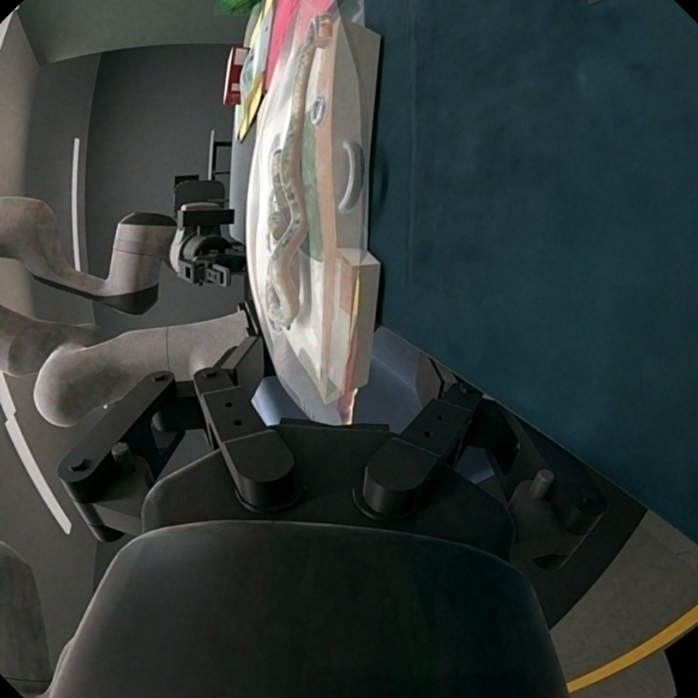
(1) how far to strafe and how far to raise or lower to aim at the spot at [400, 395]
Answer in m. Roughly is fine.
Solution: Right by 0.07 m, down by 0.14 m
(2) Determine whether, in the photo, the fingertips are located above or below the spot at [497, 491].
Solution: Above
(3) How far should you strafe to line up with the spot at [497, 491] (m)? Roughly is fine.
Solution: Right by 0.13 m
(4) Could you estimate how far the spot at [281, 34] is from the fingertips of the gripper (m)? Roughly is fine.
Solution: About 0.38 m
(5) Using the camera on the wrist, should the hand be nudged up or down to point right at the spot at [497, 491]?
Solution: Down
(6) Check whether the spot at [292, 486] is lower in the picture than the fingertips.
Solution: Yes
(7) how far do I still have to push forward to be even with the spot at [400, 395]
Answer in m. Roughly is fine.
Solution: About 0.21 m
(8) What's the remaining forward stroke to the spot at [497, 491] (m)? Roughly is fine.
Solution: About 0.04 m
